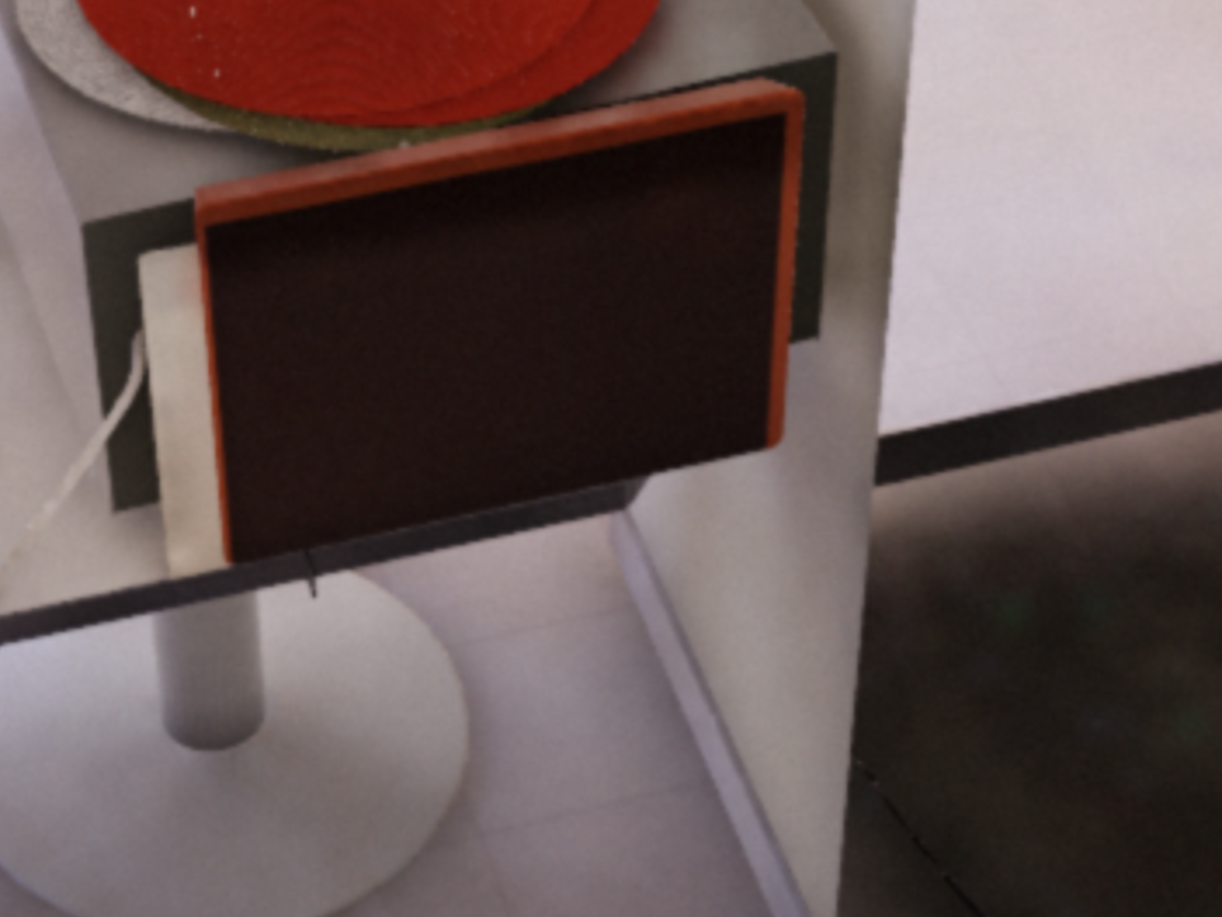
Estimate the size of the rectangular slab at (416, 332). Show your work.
Real size ≈ 46.4 cm
Endpoints: (150, 390), (794, 252)
Apparent size = √((794 − 150)² + (390 − 252)²) = 659 px
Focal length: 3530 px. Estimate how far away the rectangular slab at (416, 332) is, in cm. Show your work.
Depth = focal length × real size / apparent size = 3530 × 46.4 / 659 = 248.5 cm
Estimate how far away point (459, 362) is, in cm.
246.3
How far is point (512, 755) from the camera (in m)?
3.317
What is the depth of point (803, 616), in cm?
292.5
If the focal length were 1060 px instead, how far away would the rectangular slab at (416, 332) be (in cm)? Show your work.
Depth = focal length × real size / apparent size = 1060 × 46.4 / 659 = 74.6 cm
